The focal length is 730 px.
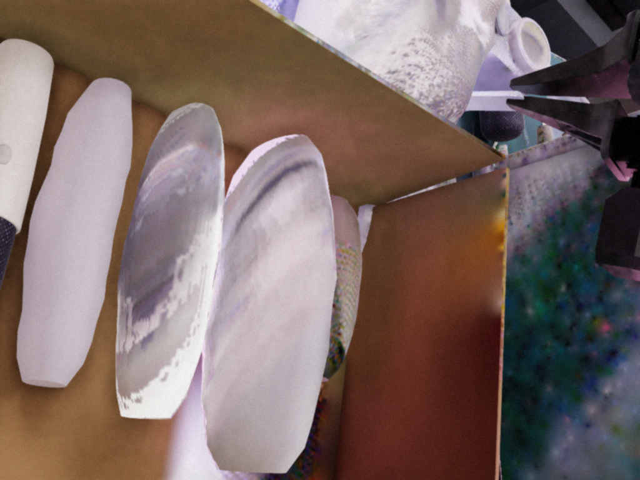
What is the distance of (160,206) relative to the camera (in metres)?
0.311

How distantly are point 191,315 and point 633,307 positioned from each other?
0.887 ft

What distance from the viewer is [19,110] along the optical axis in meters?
0.295

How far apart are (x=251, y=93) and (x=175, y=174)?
59 mm

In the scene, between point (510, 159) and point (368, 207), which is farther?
point (510, 159)

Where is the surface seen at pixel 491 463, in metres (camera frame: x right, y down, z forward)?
(0.076, 0.099, 0.324)

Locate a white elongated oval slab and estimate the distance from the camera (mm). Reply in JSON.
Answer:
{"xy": [255, 277], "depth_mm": 319}

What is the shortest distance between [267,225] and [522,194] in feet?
0.787

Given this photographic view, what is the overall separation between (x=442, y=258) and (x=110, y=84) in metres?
0.187

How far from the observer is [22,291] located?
1.021 ft

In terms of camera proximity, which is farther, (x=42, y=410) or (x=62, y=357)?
(x=42, y=410)

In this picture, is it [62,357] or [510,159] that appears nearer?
[62,357]

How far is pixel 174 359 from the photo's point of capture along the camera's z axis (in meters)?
0.293

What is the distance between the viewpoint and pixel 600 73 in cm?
39.4

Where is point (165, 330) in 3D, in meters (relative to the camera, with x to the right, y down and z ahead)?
(-0.062, 0.036, 0.295)

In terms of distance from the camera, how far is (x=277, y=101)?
35.0 cm

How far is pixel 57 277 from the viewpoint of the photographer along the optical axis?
28.5 centimetres

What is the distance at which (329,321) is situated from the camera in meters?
0.306
